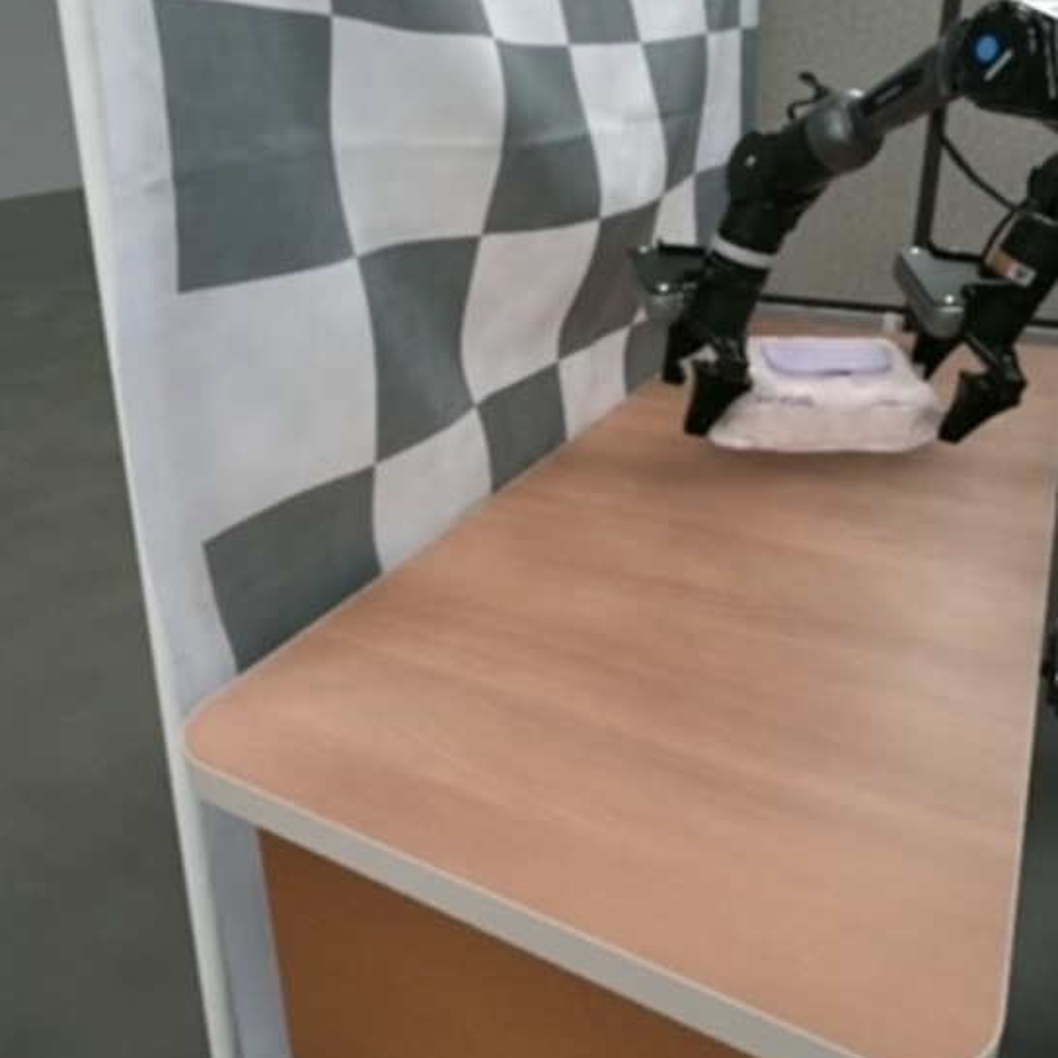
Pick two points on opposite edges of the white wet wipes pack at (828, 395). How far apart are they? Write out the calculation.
Actual span ≈ 11.1 cm
Endpoints: (828, 339), (828, 452)
Span in pixels = 452 - 339 = 113 px
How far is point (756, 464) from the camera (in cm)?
95.7
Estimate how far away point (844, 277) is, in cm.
139.5
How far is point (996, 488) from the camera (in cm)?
89.8
